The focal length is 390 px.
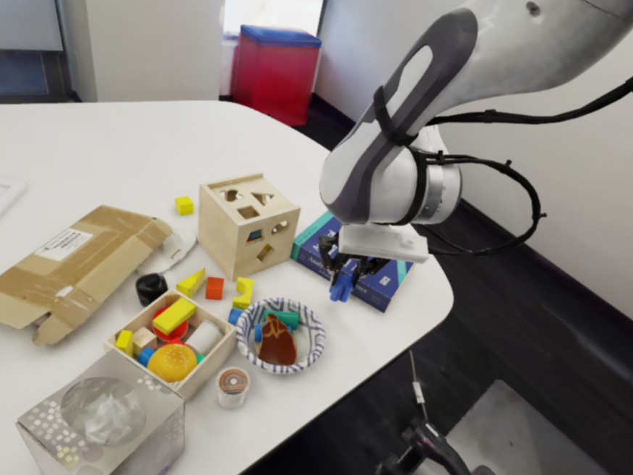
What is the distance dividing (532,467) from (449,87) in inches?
17.17

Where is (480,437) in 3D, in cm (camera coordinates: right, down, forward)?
(19.7, 24.0, 46.6)

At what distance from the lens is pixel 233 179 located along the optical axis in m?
0.788

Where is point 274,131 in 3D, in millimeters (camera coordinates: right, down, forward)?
(-139, -353, 1320)

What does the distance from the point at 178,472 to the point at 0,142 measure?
0.889 meters

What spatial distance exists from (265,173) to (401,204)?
706 millimetres

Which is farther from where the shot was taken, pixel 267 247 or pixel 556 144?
pixel 556 144

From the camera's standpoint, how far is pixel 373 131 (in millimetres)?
397

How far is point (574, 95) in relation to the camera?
78.45 inches

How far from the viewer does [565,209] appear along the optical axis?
7.063ft

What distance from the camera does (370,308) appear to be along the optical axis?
2.608 feet

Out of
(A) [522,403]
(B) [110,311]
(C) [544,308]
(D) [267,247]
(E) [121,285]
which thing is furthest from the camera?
(C) [544,308]

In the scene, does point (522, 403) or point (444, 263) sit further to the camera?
point (444, 263)

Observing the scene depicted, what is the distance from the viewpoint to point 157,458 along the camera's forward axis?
46.2 cm

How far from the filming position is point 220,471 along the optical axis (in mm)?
515

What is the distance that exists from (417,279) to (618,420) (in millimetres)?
1467

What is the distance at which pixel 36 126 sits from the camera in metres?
1.034

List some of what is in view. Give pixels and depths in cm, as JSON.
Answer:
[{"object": "brown cardboard package", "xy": [81, 271], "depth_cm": 64.1}, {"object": "small white cup", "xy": [238, 378], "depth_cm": 57.0}, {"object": "yellow wedge", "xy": [186, 288], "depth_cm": 69.8}, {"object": "blue block", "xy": [344, 290], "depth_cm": 73.3}, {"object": "wooden shape sorter box", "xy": [214, 237], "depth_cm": 76.8}, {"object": "grey tissue box", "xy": [101, 411], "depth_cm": 39.6}]
